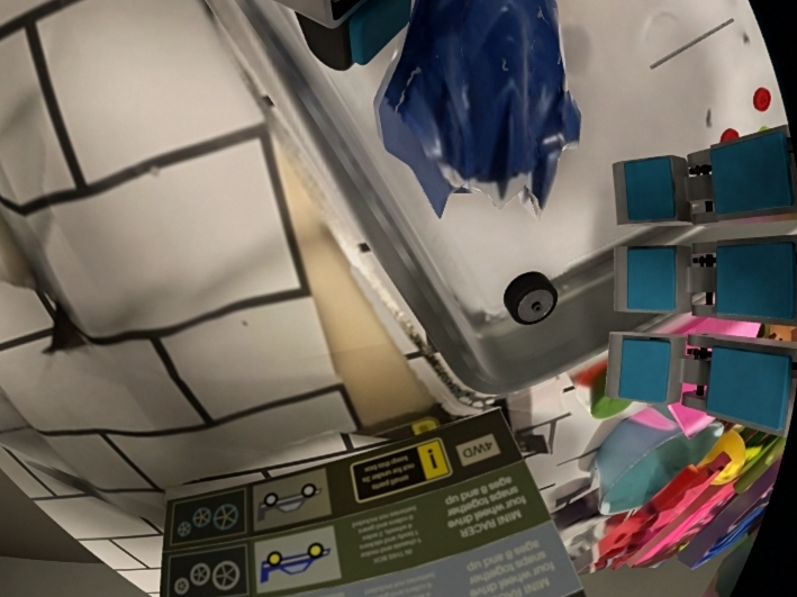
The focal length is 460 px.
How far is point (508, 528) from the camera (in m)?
0.205
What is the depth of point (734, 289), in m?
0.117
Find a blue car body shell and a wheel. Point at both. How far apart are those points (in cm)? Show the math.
Blue car body shell: pixel (505, 56), depth ≈ 12.8 cm
Wheel: pixel (523, 305), depth ≈ 20.3 cm
Difference in the image plane ≈ 8.3 cm
Depth difference = 20.3 − 12.8 = 7.5 cm
Straight-line distance = √(difference in the image plane² + depth difference²) = √(8.3² + 7.5²) = 11.2 cm
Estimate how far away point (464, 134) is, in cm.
14.8
